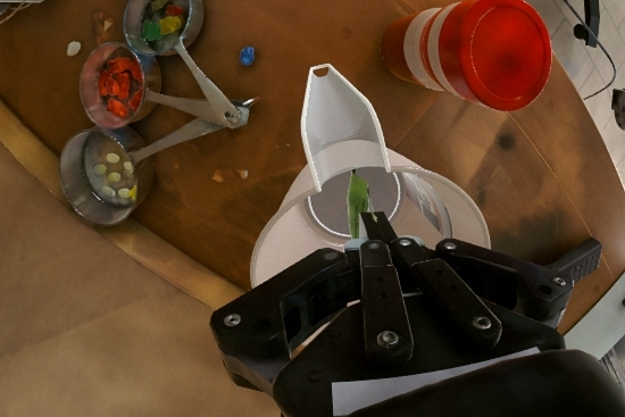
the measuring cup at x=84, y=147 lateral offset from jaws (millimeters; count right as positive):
-258
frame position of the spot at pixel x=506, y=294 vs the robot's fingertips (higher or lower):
lower
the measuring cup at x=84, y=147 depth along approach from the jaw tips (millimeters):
87
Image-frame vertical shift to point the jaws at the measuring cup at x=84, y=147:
up
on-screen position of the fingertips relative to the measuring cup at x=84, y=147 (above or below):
below
